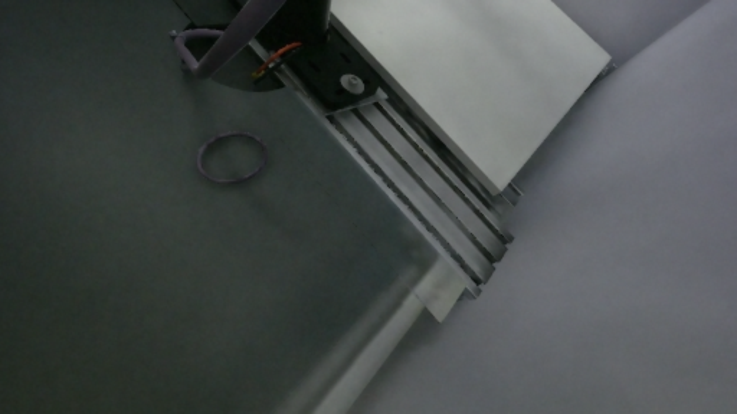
> For the surface at (294,398) and the surface at (642,164), which is farther from the camera? Format: JSON
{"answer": "surface at (642,164)"}
> depth check: the surface at (284,45) beyond the surface at (359,370)? Format: JSON
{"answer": true}
> What's the z-distance of the surface at (64,135) from the camera in m? Format: JSON
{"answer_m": 0.152}
> What's the camera depth reading for the surface at (107,278) in m? Format: JSON
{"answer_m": 0.132}
> the camera and the surface at (644,282) more than 0.2 meters apart? Format: JSON
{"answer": false}
